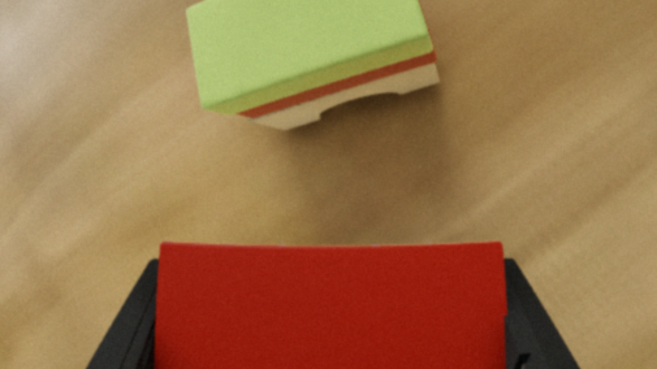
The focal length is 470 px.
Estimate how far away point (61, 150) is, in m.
0.211
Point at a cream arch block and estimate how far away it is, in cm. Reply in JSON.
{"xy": [405, 86], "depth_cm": 15.2}
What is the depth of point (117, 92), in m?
0.202
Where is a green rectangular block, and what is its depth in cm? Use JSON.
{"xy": [328, 7], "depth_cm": 10.9}
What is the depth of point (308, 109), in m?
0.150
